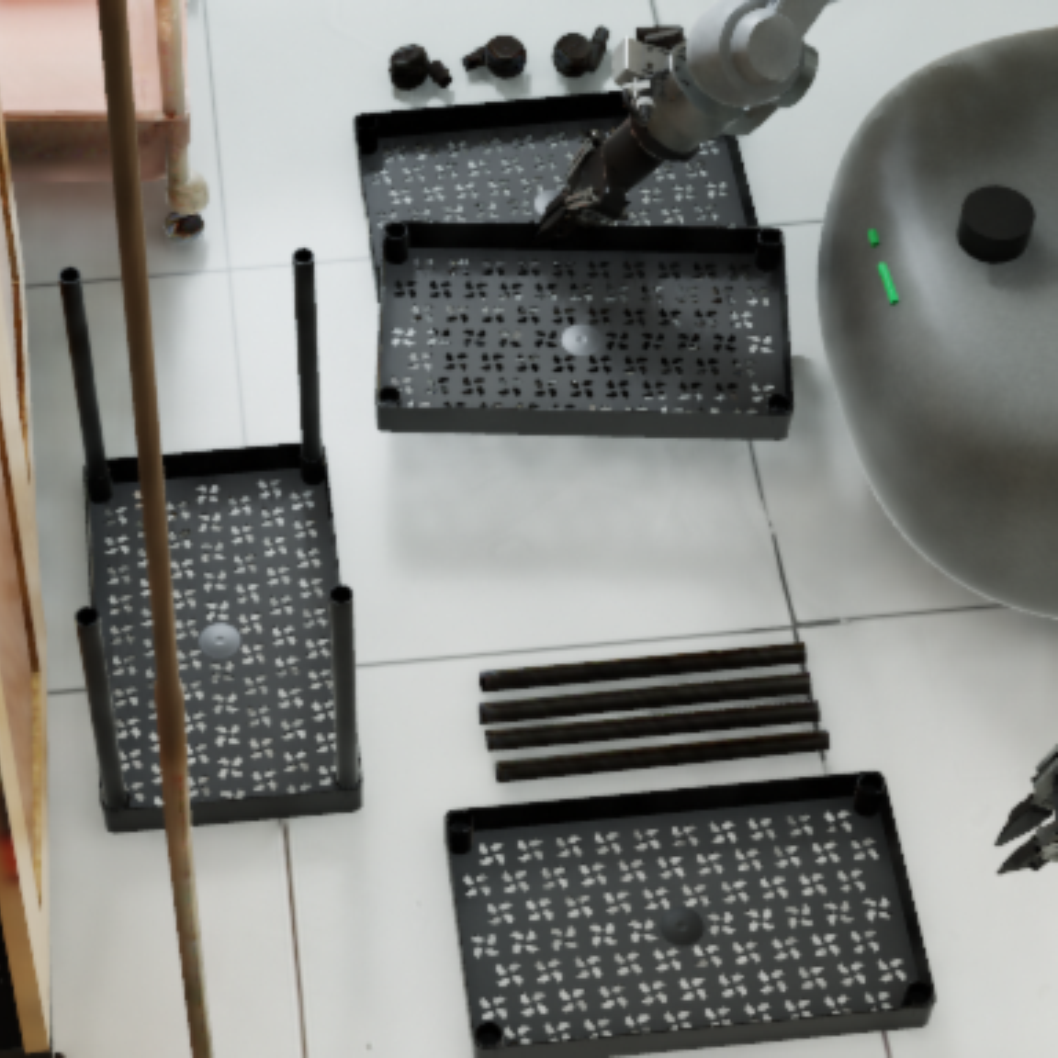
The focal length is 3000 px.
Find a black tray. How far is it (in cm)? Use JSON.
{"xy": [775, 425], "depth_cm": 259.6}
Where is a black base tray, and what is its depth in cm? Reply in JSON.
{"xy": [271, 461], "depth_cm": 267.6}
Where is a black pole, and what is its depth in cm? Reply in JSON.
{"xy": [345, 756], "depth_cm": 241.2}
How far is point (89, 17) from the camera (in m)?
2.936
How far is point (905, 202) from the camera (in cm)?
253.1
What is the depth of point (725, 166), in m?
2.894
